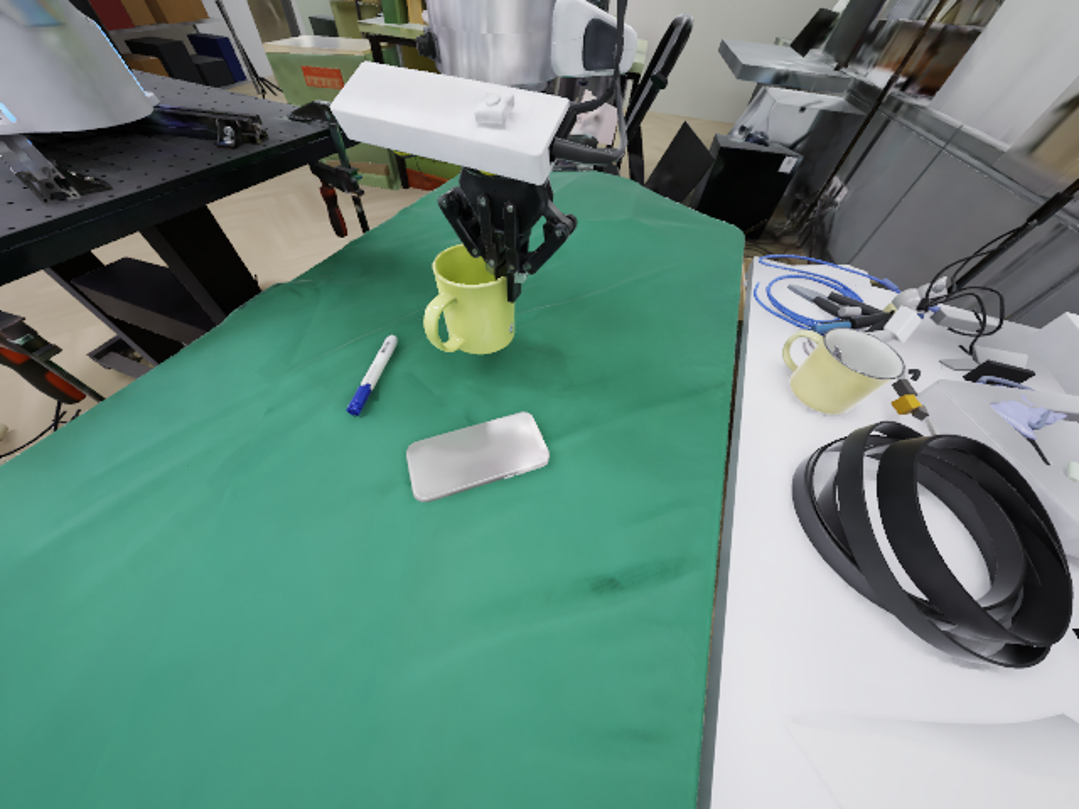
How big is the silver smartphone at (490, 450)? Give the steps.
Real span ≈ 14.7 cm
Edge pixels: (409, 475), (541, 436)
Apparent span = √((541 − 409)² + (475 − 436)²) = 138 px
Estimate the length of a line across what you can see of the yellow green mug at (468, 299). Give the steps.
Real span ≈ 7.6 cm
Edge pixels: (433, 299), (507, 299)
Apparent span = 507 − 433 = 74 px
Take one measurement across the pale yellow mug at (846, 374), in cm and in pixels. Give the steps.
Real span ≈ 9.9 cm
Edge pixels: (820, 335), (863, 399)
Apparent span = √((863 − 820)² + (399 − 335)²) = 77 px
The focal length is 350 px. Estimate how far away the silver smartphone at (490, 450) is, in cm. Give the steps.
Depth = focal length × real span / apparent span = 350 × 14.7 / 138 = 37.3 cm
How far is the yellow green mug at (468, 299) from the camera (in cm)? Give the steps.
Depth = focal length × real span / apparent span = 350 × 7.6 / 74 = 35.9 cm
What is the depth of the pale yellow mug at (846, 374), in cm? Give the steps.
Depth = focal length × real span / apparent span = 350 × 9.9 / 77 = 45.0 cm
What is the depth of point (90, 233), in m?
0.387
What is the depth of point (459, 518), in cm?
34.7
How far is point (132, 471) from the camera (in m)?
0.356
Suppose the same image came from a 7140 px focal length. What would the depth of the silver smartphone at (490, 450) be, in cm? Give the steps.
Depth = focal length × real span / apparent span = 7140 × 14.7 / 138 = 760.6 cm
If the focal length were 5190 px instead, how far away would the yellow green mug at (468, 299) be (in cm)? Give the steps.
Depth = focal length × real span / apparent span = 5190 × 7.6 / 74 = 533.0 cm
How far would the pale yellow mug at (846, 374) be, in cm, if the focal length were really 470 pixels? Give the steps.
Depth = focal length × real span / apparent span = 470 × 9.9 / 77 = 60.4 cm
